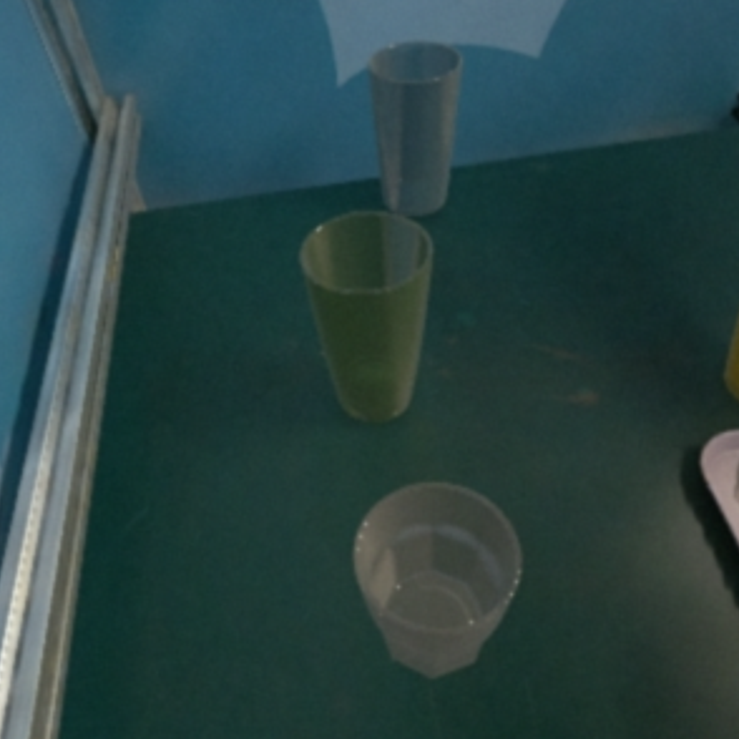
The scene depth at the tall pale blue glass at pixel x=410, y=167 is 0.64 m.
The scene depth at the point at x=679, y=295 is 0.59 m.
The scene depth at the point at x=644, y=448 is 0.48 m.
The scene depth at the tall green glass at pixel x=383, y=330 is 0.42 m.
